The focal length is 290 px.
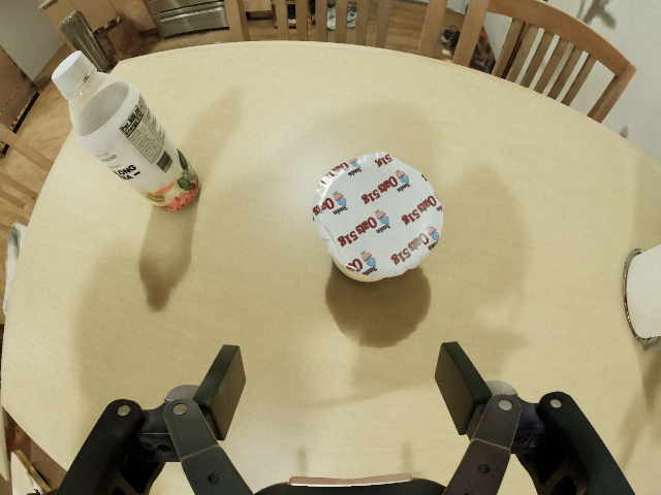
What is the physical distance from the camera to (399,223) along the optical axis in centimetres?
20.6

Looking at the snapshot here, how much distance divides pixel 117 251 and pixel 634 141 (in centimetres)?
114.4

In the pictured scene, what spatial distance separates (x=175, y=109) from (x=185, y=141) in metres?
0.079

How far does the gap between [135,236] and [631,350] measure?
696 mm

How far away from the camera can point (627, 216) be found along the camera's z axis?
29.3 cm

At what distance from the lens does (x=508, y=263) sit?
276 millimetres

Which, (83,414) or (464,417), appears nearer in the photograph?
(464,417)

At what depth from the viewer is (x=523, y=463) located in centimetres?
6.3

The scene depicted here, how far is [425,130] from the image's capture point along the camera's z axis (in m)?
0.328

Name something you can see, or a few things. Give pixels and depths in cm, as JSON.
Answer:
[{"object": "chair", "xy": [547, 21], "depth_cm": 35.3}, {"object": "bottle", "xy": [126, 127], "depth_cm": 17.0}]

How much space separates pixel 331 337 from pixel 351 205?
4.96 inches

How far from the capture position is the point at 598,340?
24.2cm

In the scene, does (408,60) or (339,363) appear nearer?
(339,363)

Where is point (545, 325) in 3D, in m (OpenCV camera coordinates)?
(0.244, 0.088, 0.254)

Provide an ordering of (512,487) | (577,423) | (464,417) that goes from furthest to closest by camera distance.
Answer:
1. (512,487)
2. (464,417)
3. (577,423)

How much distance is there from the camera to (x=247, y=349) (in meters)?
0.256

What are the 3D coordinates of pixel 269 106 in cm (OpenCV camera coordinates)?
(-8.1, -18.7, 34.3)

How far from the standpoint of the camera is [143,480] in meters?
0.056
